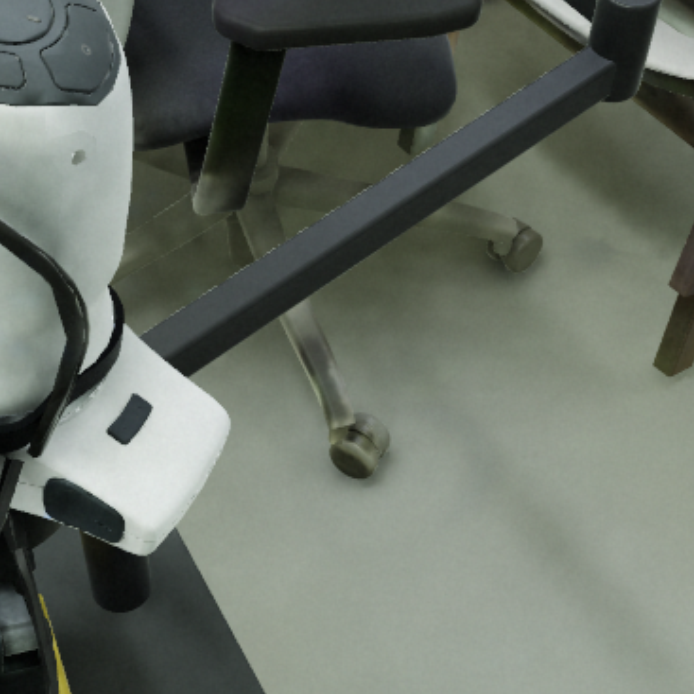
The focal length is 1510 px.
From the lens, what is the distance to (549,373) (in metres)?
1.912

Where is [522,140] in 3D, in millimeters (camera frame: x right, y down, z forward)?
(88, -103, 775)

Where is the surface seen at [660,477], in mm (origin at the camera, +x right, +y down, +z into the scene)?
(376, 157, 1818)

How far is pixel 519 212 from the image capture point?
2.087m

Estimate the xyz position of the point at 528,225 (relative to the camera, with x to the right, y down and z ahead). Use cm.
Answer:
(23.4, -15.5, 198.7)

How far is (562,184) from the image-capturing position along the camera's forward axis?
6.970ft

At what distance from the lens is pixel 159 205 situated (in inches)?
81.45

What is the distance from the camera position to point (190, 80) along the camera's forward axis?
4.949 feet

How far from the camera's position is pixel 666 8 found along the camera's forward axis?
5.437 feet

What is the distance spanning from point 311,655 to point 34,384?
1202 millimetres

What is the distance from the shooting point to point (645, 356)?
1936mm

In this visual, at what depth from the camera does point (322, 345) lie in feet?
5.784

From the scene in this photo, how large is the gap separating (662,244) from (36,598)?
64.33 inches

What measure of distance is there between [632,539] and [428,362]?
0.346m

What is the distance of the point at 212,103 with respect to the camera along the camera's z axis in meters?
1.503
